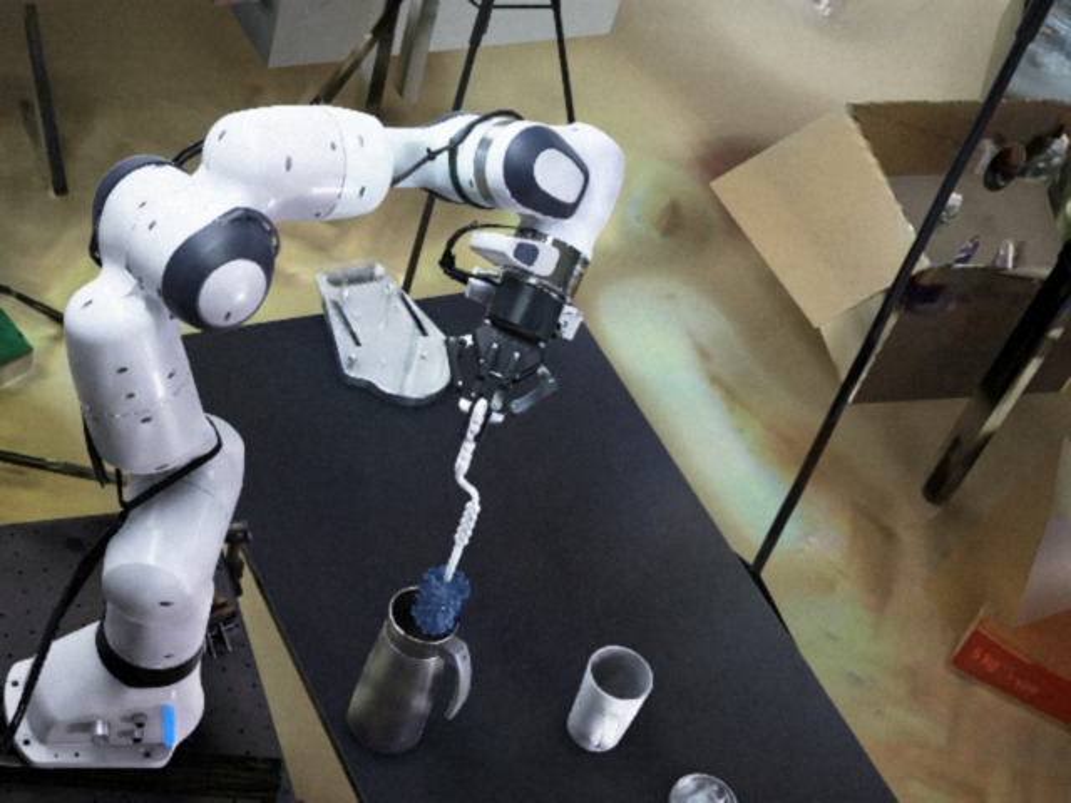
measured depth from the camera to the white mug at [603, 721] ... 2.3m
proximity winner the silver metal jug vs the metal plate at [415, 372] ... The silver metal jug
